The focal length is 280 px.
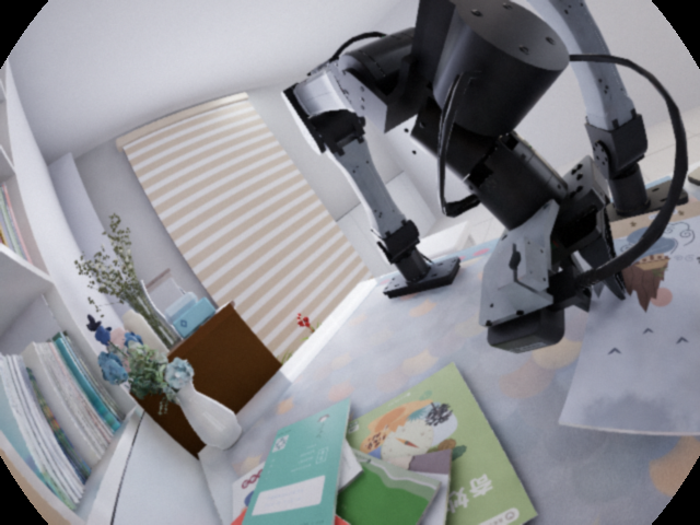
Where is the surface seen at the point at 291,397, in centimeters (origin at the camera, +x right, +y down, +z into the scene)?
(-12.3, 28.4, 52.2)

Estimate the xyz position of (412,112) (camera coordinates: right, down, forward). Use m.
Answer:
(0.048, -0.114, 0.183)

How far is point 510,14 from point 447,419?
0.334 meters

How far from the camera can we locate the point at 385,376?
0.405 meters

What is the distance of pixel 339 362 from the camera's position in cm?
53.8

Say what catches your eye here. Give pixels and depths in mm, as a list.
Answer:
- white flower vase (218, 432): 445 mm
- teal green book (310, 481): 251 mm
- tissue pack (195, 316): 683 mm

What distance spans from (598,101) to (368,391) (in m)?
0.516

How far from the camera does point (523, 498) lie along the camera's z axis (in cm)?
12.6

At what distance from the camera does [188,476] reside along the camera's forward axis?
358mm

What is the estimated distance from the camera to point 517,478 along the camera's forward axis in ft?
0.473

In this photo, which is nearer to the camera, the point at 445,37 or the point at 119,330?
the point at 445,37

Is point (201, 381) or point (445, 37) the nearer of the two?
point (445, 37)

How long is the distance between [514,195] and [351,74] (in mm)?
135

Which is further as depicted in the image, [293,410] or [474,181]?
[293,410]

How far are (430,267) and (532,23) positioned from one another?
1.758 ft

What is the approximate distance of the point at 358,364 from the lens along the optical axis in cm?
48.7

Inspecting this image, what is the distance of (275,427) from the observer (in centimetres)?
45.1

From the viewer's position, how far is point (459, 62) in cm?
9.3
